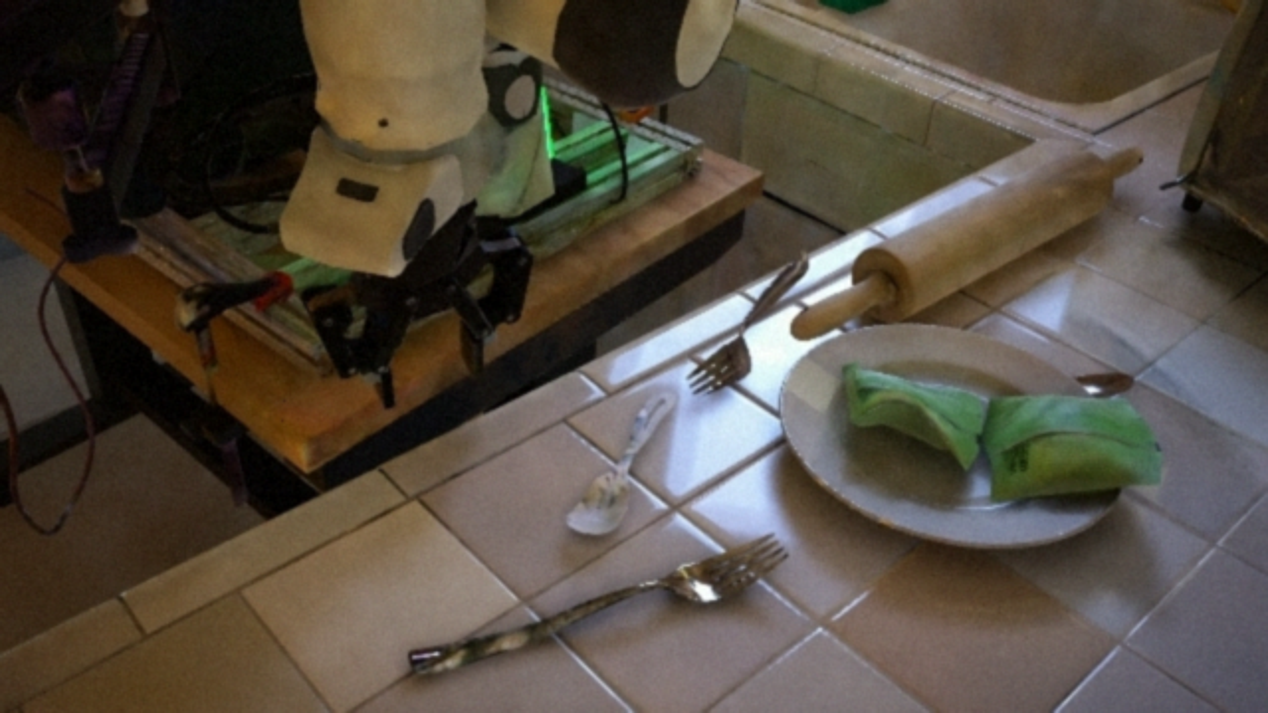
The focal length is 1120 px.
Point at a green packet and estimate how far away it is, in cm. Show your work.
Position in the image: (1062, 454)
Opposite edges: (986, 450), (1154, 439)
Apparent span = √((1154 - 986)² + (450 - 439)²) = 168 px
True span ≈ 9.6 cm
Depth = focal length × true span / apparent span = 1120 × 9.6 / 168 = 64.0 cm
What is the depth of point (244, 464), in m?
1.771
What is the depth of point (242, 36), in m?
1.090
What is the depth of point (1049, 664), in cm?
57.9
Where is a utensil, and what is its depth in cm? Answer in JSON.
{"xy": [777, 288], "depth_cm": 83.9}
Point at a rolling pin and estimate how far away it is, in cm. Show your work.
Position in the image: (1058, 191)
Opposite edges: (950, 207), (983, 275)
Apparent span = √((983 - 950)² + (275 - 207)²) = 76 px
True span ≈ 5.7 cm
Depth = focal length × true span / apparent span = 1120 × 5.7 / 76 = 84.0 cm
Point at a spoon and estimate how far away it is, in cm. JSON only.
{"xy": [603, 494], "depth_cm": 66.2}
